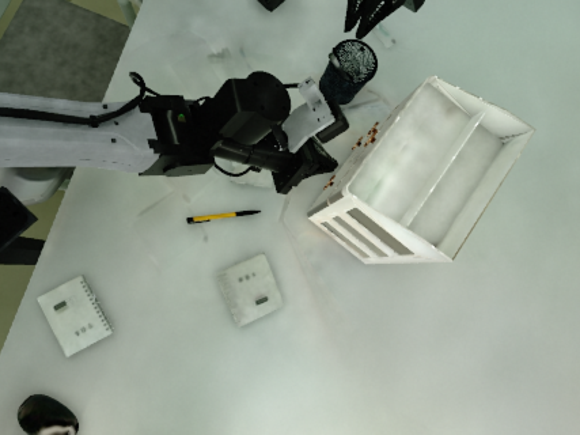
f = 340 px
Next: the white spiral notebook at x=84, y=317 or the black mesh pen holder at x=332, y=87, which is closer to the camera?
The white spiral notebook.
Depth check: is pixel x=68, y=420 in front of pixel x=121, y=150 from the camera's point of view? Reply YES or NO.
NO.
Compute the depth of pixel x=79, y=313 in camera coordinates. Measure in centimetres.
54.9 cm.
